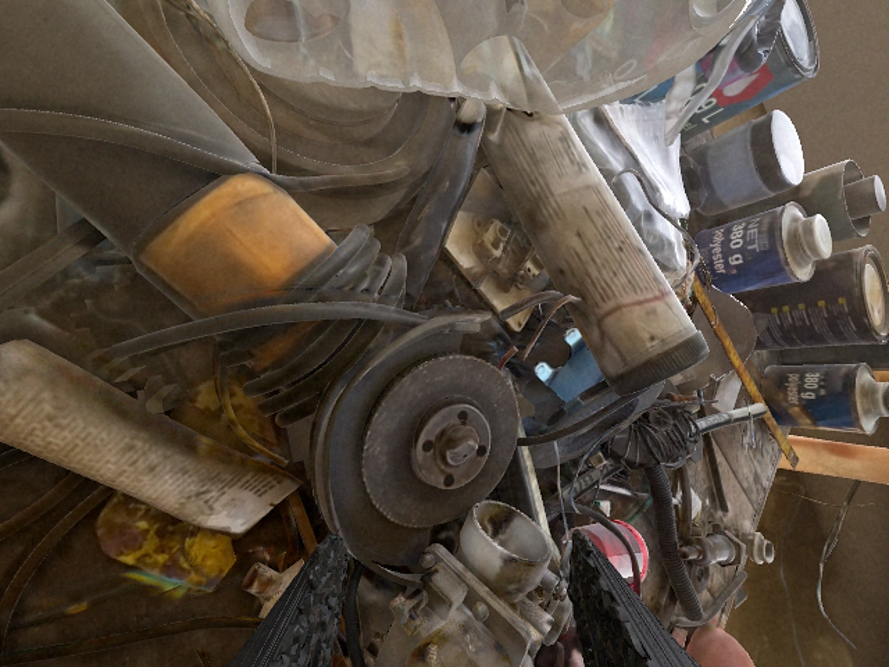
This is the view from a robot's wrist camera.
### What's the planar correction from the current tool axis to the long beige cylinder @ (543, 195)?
Right by 5.7 cm, up by 6.4 cm

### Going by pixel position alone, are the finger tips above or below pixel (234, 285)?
Below

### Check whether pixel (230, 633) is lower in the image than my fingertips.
Yes

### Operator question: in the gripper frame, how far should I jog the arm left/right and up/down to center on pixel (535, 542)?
Right by 4.4 cm, down by 8.7 cm

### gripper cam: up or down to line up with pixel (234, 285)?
Up

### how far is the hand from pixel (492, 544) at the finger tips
7.8 cm

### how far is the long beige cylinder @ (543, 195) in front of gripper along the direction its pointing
17.9 cm

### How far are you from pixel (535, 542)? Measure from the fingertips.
11.3 cm

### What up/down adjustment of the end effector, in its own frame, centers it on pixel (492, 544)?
Down by 6.3 cm

